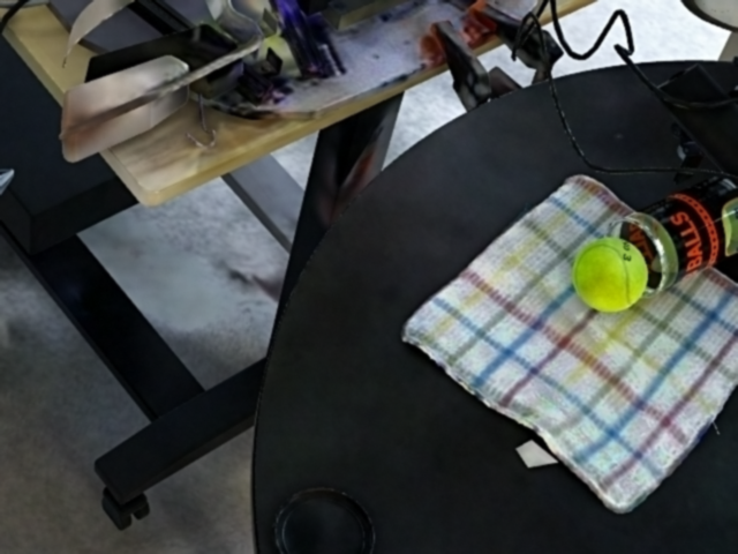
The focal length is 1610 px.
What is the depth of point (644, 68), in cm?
166.5
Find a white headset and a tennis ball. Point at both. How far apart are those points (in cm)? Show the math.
White headset: at (206, 59), depth ≈ 152.8 cm
Tennis ball: at (603, 268), depth ≈ 141.0 cm
Difference across the image ≈ 41.1 cm
Depth difference = 152.8 - 141.0 = 11.8 cm
Total distance = √(difference across the image² + depth difference²) = √(41.1² + 11.8²) = 42.8 cm
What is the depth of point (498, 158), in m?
1.554
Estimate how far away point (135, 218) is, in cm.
239.3
